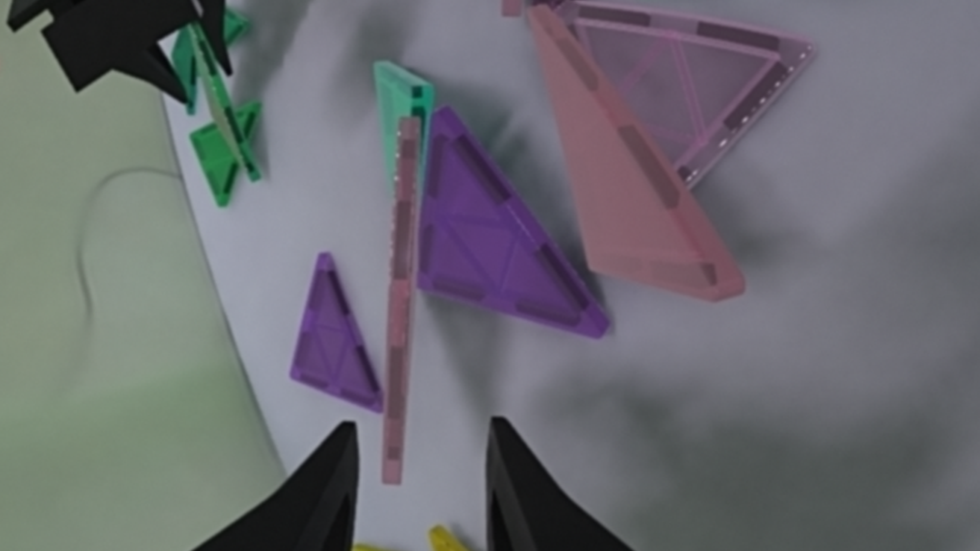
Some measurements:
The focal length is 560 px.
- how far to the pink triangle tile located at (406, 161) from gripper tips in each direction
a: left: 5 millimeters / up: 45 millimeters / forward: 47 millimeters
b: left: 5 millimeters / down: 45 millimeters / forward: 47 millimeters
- a
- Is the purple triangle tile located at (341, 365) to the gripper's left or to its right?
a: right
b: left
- b
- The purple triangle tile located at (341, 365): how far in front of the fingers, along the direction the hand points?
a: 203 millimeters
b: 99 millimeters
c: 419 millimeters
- b
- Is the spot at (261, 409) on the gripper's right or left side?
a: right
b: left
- b
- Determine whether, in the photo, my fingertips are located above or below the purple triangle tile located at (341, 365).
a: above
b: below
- b
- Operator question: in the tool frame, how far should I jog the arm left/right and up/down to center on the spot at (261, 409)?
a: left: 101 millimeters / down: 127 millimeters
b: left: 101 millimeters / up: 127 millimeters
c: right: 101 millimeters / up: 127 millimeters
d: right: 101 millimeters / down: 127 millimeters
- a
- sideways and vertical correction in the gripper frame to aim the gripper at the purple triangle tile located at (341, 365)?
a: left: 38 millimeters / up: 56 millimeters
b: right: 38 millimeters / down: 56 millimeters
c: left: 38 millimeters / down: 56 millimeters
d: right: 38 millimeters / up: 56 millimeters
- c
